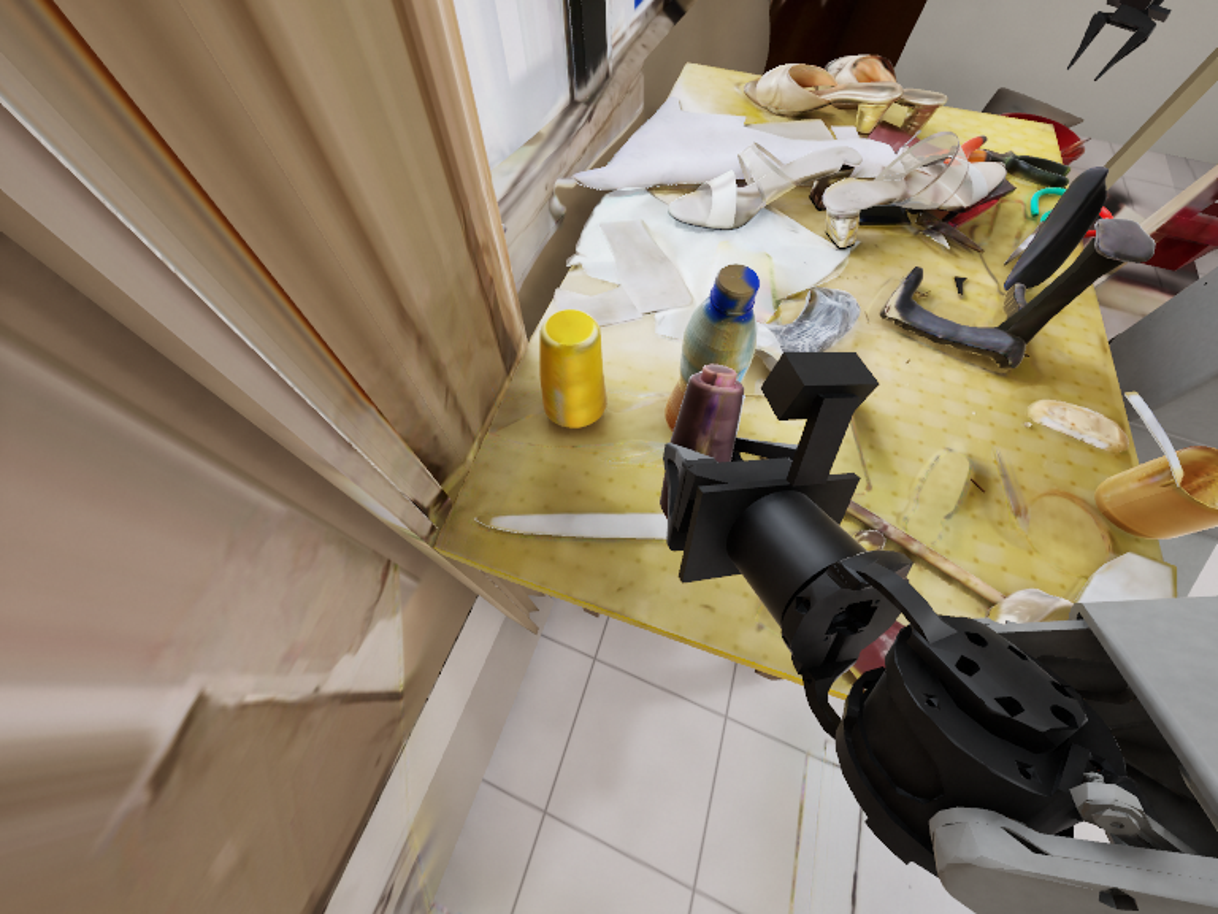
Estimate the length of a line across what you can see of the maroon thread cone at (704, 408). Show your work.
Actual span ≈ 4.1 cm
Edges: (682, 401), (738, 419)
Span in the image = √((738 - 682)² + (419 - 401)²) = 59 px
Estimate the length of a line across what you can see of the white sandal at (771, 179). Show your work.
Actual span ≈ 26.4 cm
Edges: (674, 200), (862, 160)
Span in the image = √((862 - 674)² + (200 - 160)²) = 192 px
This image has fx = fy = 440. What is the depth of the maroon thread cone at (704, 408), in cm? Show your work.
Depth = focal length × actual span / span in the image = 440 × 4.1 / 59 = 30.6 cm
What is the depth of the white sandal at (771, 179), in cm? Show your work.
Depth = focal length × actual span / span in the image = 440 × 26.4 / 192 = 60.5 cm
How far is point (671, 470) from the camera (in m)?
0.32
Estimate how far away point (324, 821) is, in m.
0.47
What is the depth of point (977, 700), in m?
0.14
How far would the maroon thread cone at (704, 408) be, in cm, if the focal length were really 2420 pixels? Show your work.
Depth = focal length × actual span / span in the image = 2420 × 4.1 / 59 = 168.2 cm
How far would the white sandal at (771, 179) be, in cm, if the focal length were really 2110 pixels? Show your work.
Depth = focal length × actual span / span in the image = 2110 × 26.4 / 192 = 290.1 cm
